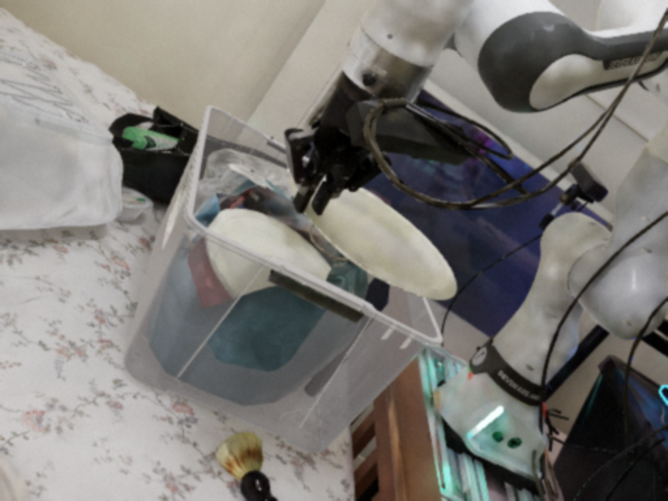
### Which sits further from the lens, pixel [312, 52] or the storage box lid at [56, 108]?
Pixel [312, 52].

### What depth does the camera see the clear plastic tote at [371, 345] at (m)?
1.009 meters.

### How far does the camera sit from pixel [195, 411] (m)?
Maybe 1.049 meters.

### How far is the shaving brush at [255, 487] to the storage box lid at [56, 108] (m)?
roughly 0.552 meters

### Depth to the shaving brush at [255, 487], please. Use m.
The depth is 0.936 meters.

